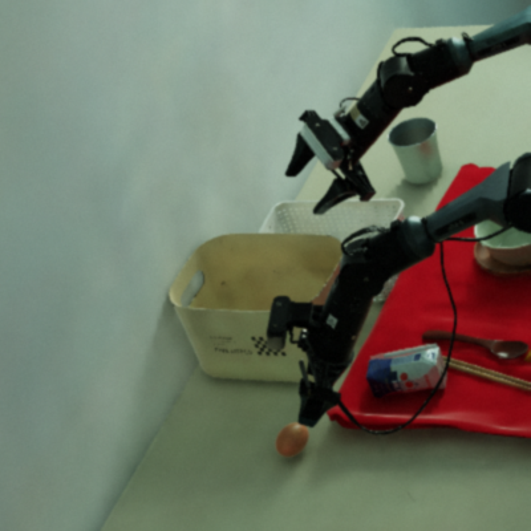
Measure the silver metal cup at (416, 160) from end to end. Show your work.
Physical size ≈ 10.1 cm
Edges: (409, 119), (420, 183)
Apparent size = √((420 − 409)² + (183 − 119)²) = 65 px
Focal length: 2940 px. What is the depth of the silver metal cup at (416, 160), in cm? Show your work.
Distance = focal length × physical size / apparent size = 2940 × 10.1 / 65 = 456.8 cm
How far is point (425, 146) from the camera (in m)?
4.486
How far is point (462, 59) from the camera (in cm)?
412.4
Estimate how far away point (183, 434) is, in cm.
420.5
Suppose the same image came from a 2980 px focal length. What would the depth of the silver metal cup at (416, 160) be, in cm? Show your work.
Distance = focal length × physical size / apparent size = 2980 × 10.1 / 65 = 463.0 cm
